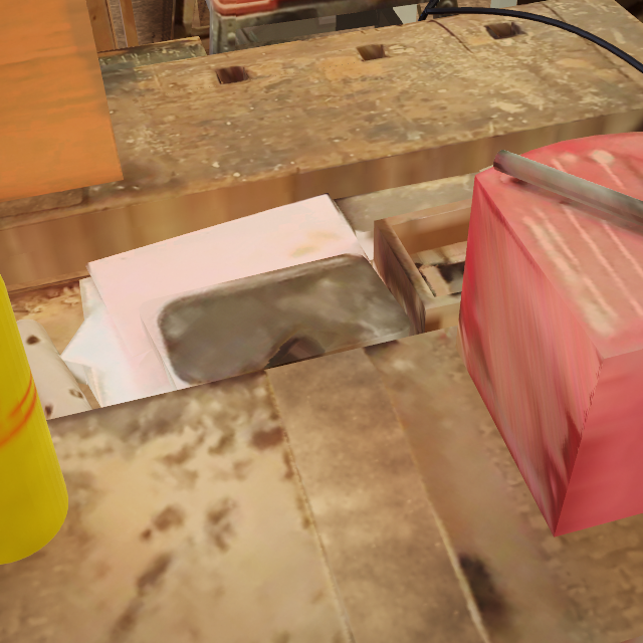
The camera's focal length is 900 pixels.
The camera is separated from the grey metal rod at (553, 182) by 48cm.
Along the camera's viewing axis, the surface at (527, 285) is 46cm out.
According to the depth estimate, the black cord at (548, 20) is 88cm from the camera.
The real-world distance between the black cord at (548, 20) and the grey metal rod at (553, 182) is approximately 47cm.
